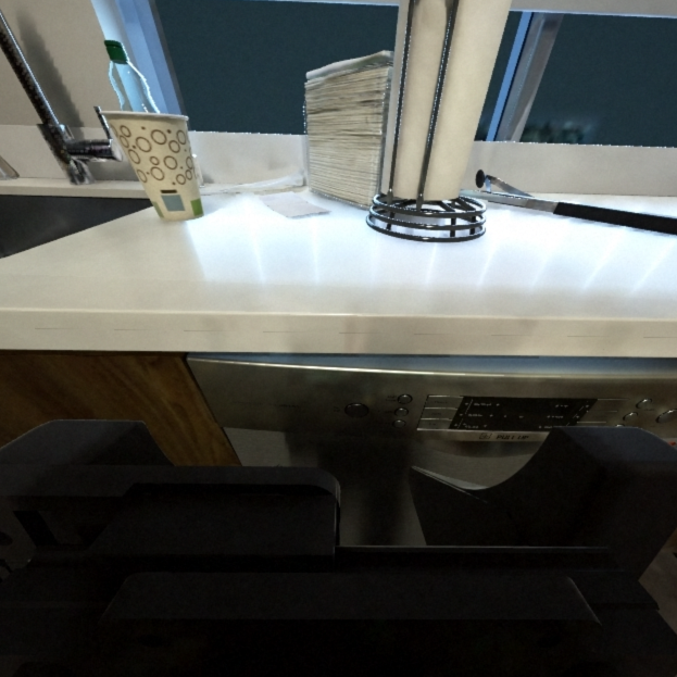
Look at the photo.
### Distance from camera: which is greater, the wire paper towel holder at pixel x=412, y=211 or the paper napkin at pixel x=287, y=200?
The more distant is the paper napkin.

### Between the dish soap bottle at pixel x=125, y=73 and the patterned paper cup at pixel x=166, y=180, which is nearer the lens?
The patterned paper cup is nearer.

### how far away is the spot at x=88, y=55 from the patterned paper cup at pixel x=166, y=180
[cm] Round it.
About 52 cm.

